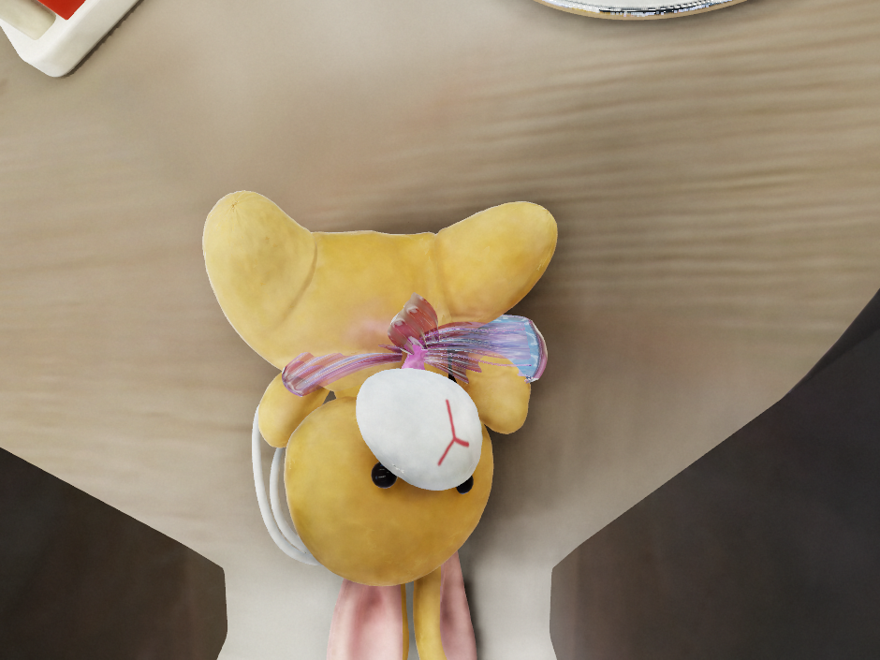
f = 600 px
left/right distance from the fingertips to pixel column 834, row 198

Right: 76 millimeters.

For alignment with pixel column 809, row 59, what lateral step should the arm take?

Right: 75 millimeters.

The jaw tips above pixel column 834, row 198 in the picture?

No.

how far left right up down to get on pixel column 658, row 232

Right: 49 millimeters / up: 56 millimeters.

